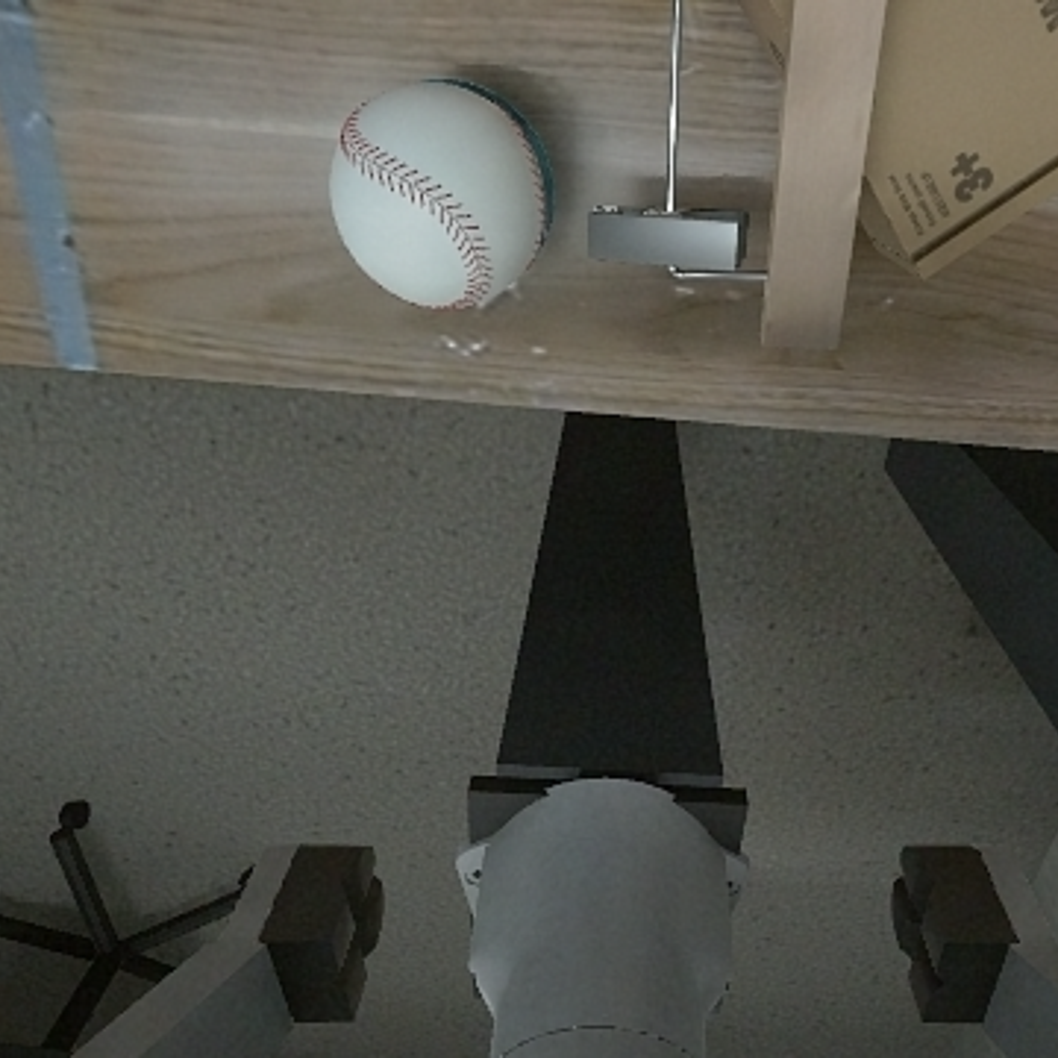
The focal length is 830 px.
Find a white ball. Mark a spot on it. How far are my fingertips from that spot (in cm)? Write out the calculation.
Where the fingertips would meet: at (637, 864), depth ≈ 12.6 cm
White ball: at (421, 230), depth ≈ 25.9 cm
Ahead = object depth - fingertip depth = 25.9 - 12.6 = 13.3 cm
Right of the fingertips ≈ -6.8 cm
Down from the fingertips ≈ -14.5 cm
Total distance = √(ahead² + right² + down²) = √(13.3² + (-6.8)² + (-14.5)²) = 20.8 cm
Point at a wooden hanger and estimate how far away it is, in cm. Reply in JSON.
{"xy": [809, 110], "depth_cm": 26.5}
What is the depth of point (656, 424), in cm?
103.2
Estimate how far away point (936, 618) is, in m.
1.467
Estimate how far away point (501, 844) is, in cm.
50.0
